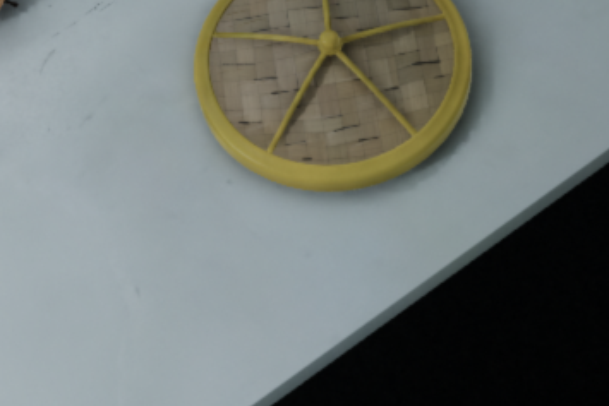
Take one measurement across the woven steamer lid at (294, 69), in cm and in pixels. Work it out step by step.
Real span ≈ 22.1 cm
Opposite edges: (194, 69), (471, 69)
Span in the image = 471 − 194 = 277 px
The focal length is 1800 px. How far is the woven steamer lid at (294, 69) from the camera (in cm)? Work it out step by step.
Depth = focal length × real span / span in the image = 1800 × 22.1 / 277 = 143.6 cm
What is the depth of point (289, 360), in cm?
134.0
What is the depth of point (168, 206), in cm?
141.9
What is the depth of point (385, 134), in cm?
139.8
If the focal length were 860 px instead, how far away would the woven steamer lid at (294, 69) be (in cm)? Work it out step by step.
Depth = focal length × real span / span in the image = 860 × 22.1 / 277 = 68.6 cm
